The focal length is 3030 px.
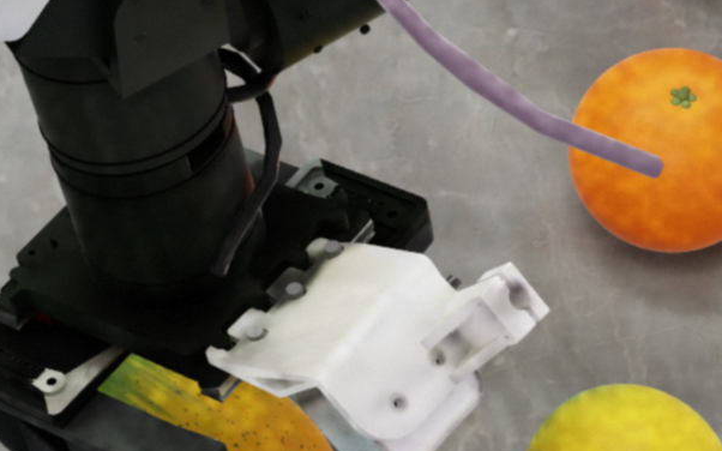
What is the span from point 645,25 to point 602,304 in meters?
0.131

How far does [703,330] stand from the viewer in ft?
3.672

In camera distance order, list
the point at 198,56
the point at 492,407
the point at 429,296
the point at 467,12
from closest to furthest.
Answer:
the point at 198,56, the point at 429,296, the point at 492,407, the point at 467,12

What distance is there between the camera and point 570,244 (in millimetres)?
1138

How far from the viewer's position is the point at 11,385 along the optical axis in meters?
0.951

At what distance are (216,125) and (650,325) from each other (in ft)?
0.883

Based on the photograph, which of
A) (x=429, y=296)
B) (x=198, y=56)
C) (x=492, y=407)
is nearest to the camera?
(x=198, y=56)

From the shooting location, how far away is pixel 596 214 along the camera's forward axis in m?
1.113

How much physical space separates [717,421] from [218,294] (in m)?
0.241

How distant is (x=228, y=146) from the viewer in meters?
0.917

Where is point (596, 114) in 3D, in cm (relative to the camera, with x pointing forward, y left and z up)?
(110.3, -8.6, 4.0)

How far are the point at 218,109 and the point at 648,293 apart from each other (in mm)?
274

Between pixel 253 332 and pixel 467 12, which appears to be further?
pixel 467 12

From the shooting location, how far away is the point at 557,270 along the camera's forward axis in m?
1.132

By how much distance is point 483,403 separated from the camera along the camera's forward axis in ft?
3.607

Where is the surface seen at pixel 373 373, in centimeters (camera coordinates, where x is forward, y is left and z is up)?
(89.6, -0.4, -4.4)

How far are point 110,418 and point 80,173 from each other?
0.273ft

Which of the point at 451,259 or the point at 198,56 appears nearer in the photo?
the point at 198,56

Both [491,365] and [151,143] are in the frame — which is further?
[491,365]

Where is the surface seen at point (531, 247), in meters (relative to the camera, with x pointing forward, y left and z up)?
(1.137, -0.064, -0.008)

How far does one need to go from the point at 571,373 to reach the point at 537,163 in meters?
0.093

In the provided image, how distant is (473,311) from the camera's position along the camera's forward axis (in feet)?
2.945

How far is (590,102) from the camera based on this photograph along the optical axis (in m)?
1.109
